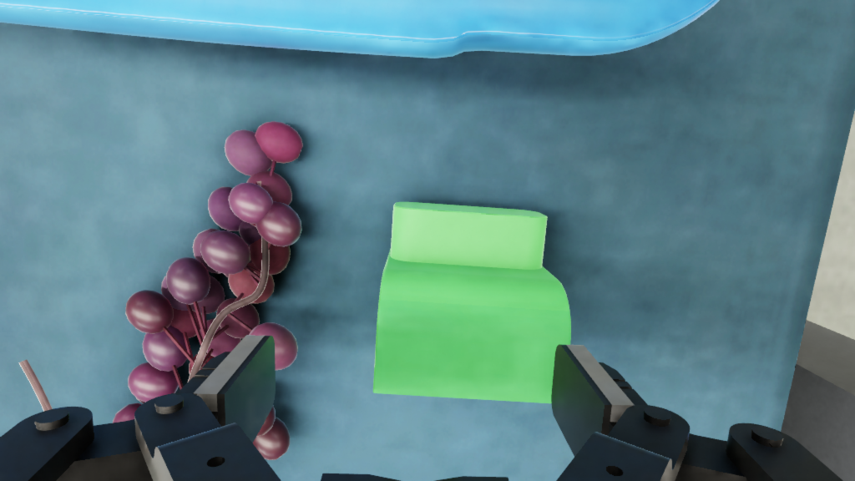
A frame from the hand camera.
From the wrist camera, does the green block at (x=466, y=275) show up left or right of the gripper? That's right.
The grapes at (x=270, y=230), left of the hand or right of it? That's left.
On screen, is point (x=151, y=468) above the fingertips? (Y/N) N.
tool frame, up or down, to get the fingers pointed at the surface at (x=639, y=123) It's up.
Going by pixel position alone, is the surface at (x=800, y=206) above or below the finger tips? In the image, the surface at (x=800, y=206) is above the finger tips.
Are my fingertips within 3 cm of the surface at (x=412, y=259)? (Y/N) N
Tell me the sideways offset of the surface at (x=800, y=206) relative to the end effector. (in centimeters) That's 17 cm to the right.
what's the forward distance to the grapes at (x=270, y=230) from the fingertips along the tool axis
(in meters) 0.05 m in the pointing direction.
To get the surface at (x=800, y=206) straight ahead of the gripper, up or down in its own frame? Move the gripper up.
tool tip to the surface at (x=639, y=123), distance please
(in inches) Looks like 6 in.
